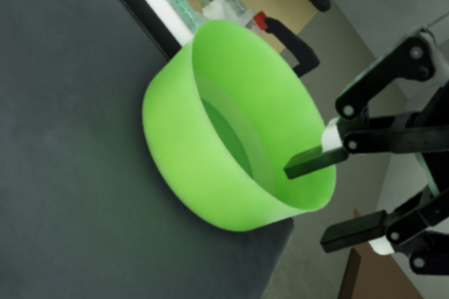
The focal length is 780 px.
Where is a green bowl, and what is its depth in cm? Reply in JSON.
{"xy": [207, 104], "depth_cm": 47.2}
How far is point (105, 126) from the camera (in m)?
0.385
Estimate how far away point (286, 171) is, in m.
0.422
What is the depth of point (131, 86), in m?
0.421
